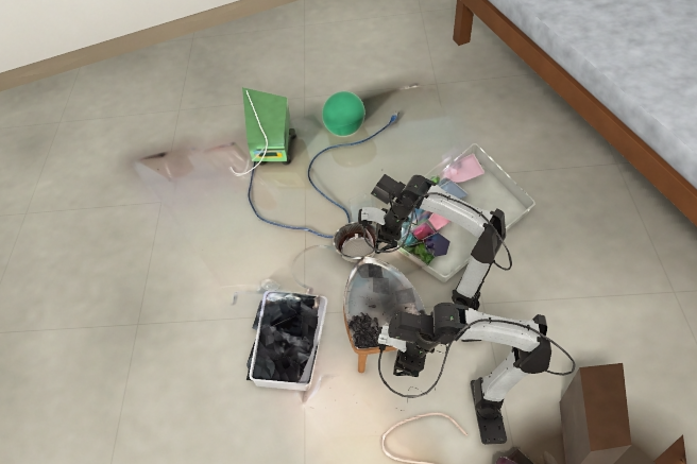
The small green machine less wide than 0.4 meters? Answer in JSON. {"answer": true}
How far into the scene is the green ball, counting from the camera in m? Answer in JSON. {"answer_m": 2.37}
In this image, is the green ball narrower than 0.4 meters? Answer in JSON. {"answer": true}
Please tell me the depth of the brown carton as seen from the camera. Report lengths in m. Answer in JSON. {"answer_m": 1.44}
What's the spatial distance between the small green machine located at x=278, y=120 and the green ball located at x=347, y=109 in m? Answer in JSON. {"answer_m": 0.30}
